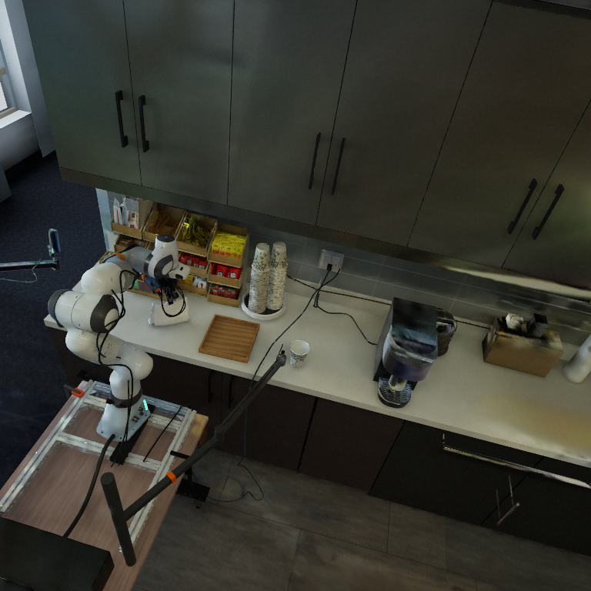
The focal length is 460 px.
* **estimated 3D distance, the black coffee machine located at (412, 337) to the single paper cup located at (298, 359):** 1.7 feet
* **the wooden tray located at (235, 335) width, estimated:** 0.7 feet
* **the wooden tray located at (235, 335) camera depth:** 7.3 feet
